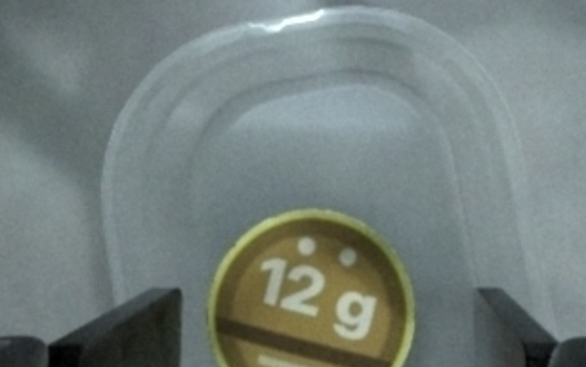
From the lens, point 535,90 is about 0.149m away.
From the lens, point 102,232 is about 0.175m away.
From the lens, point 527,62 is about 0.149m away.
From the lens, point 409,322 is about 0.112m away.
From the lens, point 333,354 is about 0.114m away.
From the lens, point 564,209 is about 0.149m away.
